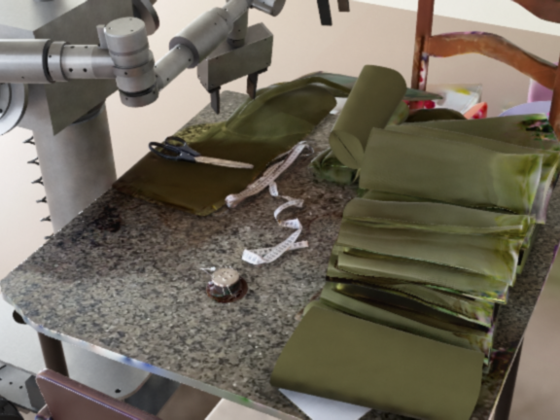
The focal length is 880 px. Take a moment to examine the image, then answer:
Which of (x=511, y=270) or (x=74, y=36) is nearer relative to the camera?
(x=511, y=270)

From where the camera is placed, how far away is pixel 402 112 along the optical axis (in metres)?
1.966

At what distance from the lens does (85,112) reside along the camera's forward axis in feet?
5.752

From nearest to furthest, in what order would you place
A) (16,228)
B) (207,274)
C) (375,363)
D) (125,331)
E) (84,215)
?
1. (375,363)
2. (125,331)
3. (207,274)
4. (84,215)
5. (16,228)

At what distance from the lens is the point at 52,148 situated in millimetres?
1810

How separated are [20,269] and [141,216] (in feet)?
0.830

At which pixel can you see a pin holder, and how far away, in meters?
(225, 284), 1.506 meters

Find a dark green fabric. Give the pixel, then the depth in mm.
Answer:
(181,180), 1809 mm

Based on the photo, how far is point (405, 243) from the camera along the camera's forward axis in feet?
4.652

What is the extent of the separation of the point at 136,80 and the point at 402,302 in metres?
0.556

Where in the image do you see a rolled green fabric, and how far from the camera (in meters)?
(371, 102), 1.836 meters

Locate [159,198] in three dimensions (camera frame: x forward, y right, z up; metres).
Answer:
(1.759, -0.239, 0.022)

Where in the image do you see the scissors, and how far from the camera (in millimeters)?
[185,157], 1862 millimeters

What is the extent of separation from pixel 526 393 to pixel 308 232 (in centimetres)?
97.2

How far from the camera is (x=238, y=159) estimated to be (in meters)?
1.870

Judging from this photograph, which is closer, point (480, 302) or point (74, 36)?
point (480, 302)

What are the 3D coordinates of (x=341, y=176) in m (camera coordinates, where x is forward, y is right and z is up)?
(1.796, 0.126, 0.069)

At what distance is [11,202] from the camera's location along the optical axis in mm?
3083

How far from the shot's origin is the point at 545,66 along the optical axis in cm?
237.8

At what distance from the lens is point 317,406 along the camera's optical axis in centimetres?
130.8

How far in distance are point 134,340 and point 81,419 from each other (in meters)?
0.321
